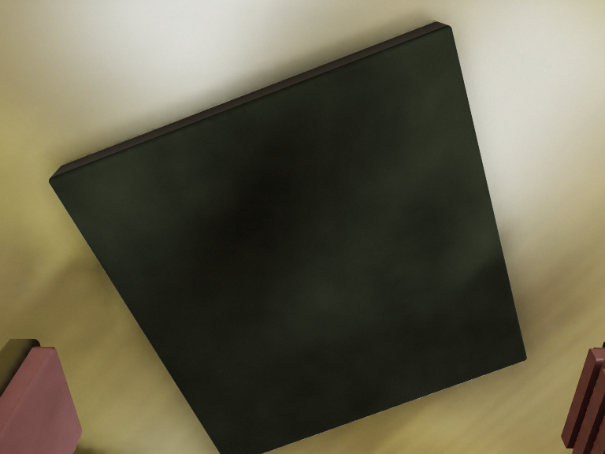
How much farther than the spot at <31, 372> is the black insert card @ <338, 238> from the camera?
A: 3.3 cm
B: 13.4 cm
C: 26.8 cm
D: 6.7 cm
-> A
Measure the straight-line distance from the black insert card @ <338, 238> to the spot at <173, 135>.
A: 3.7 cm
B: 7.9 cm
-> A
Estimate the distance between the camera and the spot at <142, 186>.
A: 18.4 cm
B: 10.4 cm
-> B
Work out how far the spot at <173, 135> is from the camera's viewpoint.
A: 10.0 cm
B: 5.6 cm
-> A
